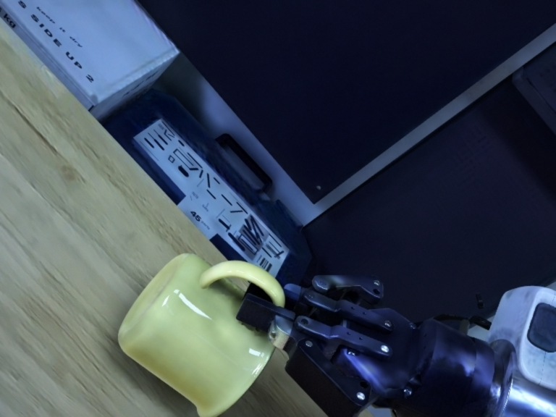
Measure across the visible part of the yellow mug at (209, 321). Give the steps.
Actual size ≈ 10.7 cm
Opposite edges: (161, 380), (257, 266)
Apparent size = sqrt((257 - 161)^2 + (380 - 266)^2) = 149 px
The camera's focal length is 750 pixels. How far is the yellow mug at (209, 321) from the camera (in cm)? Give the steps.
Distance = focal length * actual size / apparent size = 750 * 10.7 / 149 = 53.9 cm
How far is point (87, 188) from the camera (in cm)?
63.5
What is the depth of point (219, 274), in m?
0.51
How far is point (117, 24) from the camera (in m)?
1.07
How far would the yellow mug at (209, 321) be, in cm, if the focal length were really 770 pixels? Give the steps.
Distance = focal length * actual size / apparent size = 770 * 10.7 / 149 = 55.3 cm
